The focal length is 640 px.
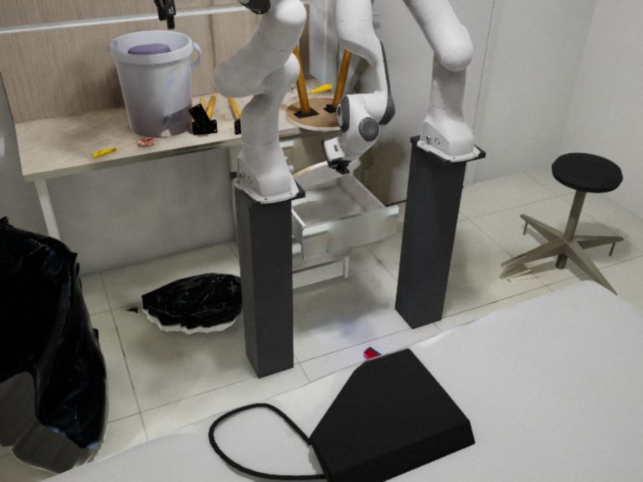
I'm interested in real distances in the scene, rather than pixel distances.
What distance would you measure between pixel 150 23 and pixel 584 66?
2.33 m

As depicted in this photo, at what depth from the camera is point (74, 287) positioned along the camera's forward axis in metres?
2.01

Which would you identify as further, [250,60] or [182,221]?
[182,221]

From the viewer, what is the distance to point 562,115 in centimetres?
361.8

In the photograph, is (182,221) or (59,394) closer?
(59,394)

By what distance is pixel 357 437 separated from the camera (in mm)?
1387

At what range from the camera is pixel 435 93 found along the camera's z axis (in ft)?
6.86

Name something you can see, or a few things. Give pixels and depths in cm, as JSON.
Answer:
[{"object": "yellow brown wooden leg", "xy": [341, 84], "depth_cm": 238.0}, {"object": "flat black box", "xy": [396, 438], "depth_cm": 138.5}, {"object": "black plastic bag", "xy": [213, 292], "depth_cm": 260.5}, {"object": "plastic bucket", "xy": [151, 99], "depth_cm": 214.3}]

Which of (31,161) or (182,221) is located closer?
(31,161)

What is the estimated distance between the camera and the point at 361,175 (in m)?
3.21

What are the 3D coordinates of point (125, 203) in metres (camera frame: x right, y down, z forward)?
(-0.843, -0.160, 2.754)

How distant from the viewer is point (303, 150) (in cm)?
240.3

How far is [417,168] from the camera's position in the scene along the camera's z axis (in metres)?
2.27

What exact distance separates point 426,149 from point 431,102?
155 mm

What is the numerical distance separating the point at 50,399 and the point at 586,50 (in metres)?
3.06

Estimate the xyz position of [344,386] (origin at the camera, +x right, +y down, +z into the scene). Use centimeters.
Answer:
(5.6, 35.1, 154.8)

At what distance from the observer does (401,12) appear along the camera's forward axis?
282.8cm

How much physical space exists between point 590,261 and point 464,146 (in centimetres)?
104.9
